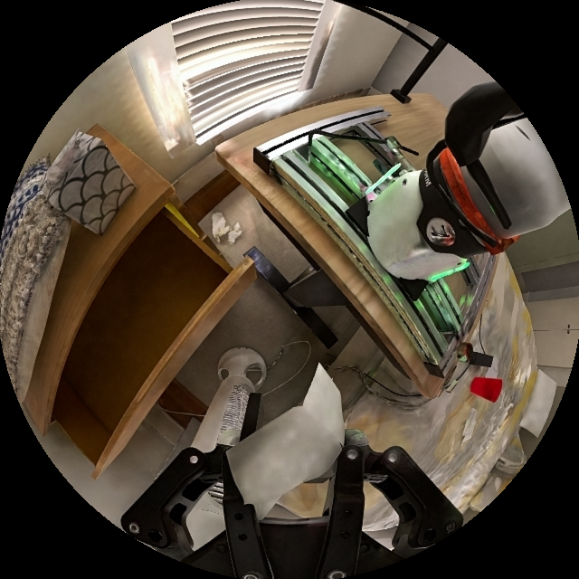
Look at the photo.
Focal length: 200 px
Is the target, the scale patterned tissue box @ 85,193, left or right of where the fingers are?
left
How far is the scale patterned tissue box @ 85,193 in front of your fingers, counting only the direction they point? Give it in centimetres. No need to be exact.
11
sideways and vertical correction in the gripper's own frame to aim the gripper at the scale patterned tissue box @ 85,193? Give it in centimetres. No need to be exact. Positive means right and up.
[-29, 18]
